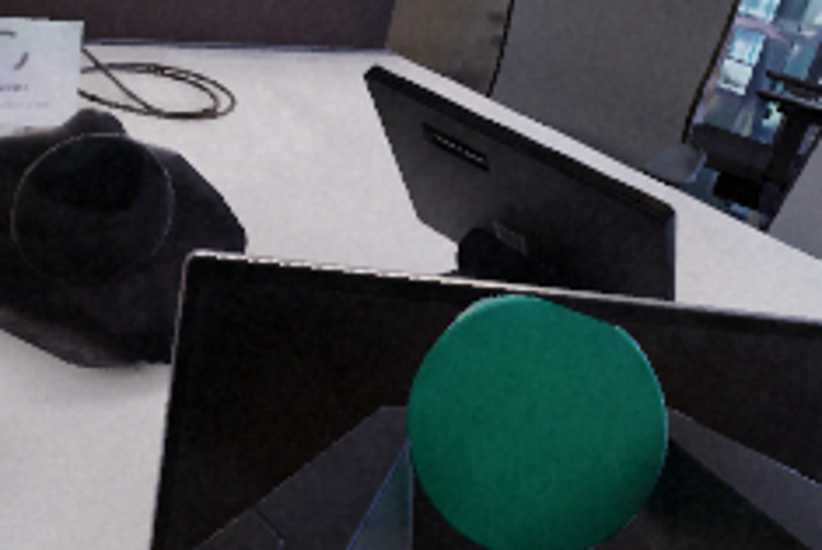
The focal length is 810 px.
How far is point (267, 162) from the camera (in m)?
0.887
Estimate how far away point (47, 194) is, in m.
0.518
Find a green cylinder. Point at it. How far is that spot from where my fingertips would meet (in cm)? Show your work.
Where the fingertips would meet: pixel (510, 448), depth ≈ 10.6 cm
Green cylinder: pixel (512, 387), depth ≈ 9.1 cm
Ahead = object depth - fingertip depth = 9.1 - 10.6 = -1.5 cm
Right of the fingertips ≈ -0.1 cm
Down from the fingertips ≈ -1.1 cm
Distance = sqrt(ahead^2 + right^2 + down^2) = sqrt((-1.5)^2 + (-0.1)^2 + (-1.1)^2) = 1.9 cm
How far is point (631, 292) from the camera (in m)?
0.536
